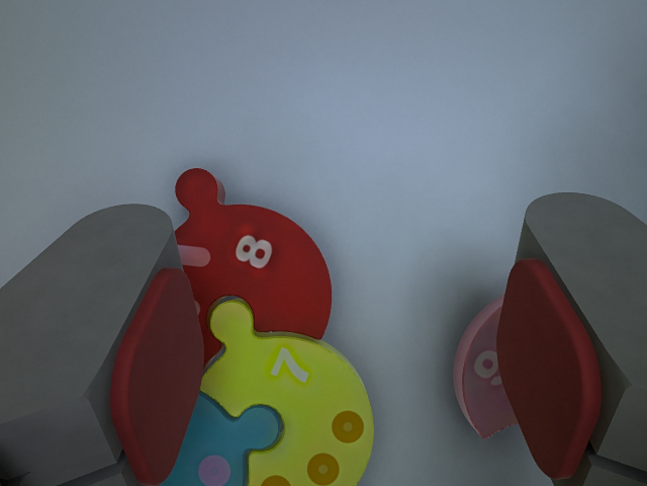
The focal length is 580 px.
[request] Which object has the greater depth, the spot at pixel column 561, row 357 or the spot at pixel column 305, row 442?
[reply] the spot at pixel column 305, row 442
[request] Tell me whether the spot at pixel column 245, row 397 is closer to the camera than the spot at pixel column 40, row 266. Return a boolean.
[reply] false
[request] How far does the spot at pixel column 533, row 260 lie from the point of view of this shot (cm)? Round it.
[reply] 10 centimetres
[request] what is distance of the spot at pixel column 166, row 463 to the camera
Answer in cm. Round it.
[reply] 10 centimetres
